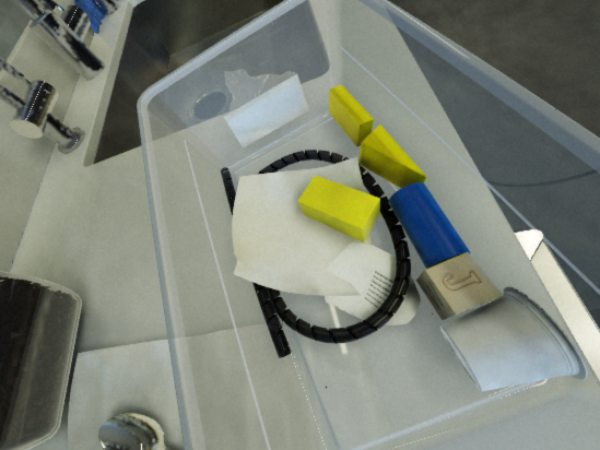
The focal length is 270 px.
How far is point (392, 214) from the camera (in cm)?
21.9
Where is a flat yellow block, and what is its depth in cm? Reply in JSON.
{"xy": [340, 98], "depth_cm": 26.2}
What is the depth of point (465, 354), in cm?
14.8
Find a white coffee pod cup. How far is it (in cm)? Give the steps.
Location: (503, 329)
Edge pixels: (470, 378), (558, 325)
Span in pixels = √((558 - 470)² + (378 - 325)²) = 103 px
Real span ≈ 5.4 cm
Distance = focal length · real span / span in pixels = 270 · 5.4 / 103 = 14.2 cm
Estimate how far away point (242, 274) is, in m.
0.207
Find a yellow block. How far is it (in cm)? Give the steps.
Location: (379, 147)
Edge pixels: (378, 175), (404, 151)
Span in pixels = √((404 - 378)² + (175 - 151)²) = 35 px
Real span ≈ 3.1 cm
Distance = focal length · real span / span in pixels = 270 · 3.1 / 35 = 23.9 cm
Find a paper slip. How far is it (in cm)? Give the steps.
Location: (364, 269)
Edge pixels: (342, 310), (374, 246)
Span in pixels = √((374 - 342)² + (310 - 246)²) = 72 px
Real span ≈ 5.7 cm
Distance = focal length · real span / span in pixels = 270 · 5.7 / 72 = 21.4 cm
